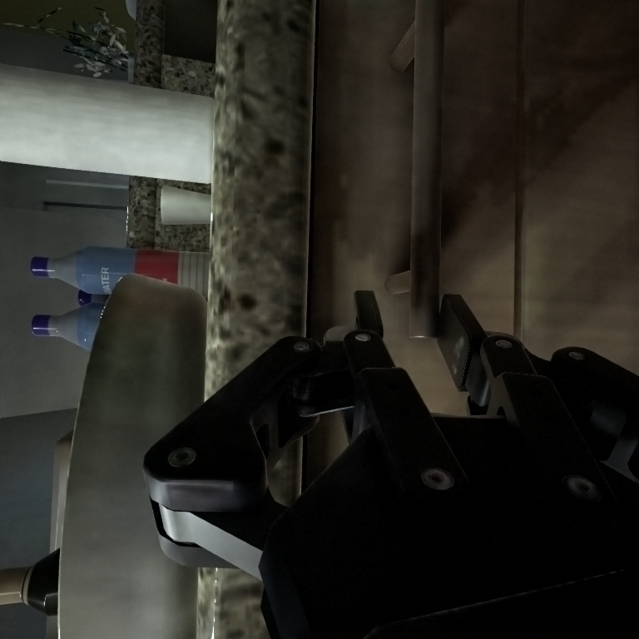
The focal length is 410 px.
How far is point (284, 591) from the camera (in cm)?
6.3
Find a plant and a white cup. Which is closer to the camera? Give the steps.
Plant: at (131, 59), depth ≈ 83.9 cm
White cup: at (186, 202), depth ≈ 53.1 cm
Depths: 53.1 < 83.9
Closer to the camera: white cup
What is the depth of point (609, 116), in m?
0.24
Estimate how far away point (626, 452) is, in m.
0.10
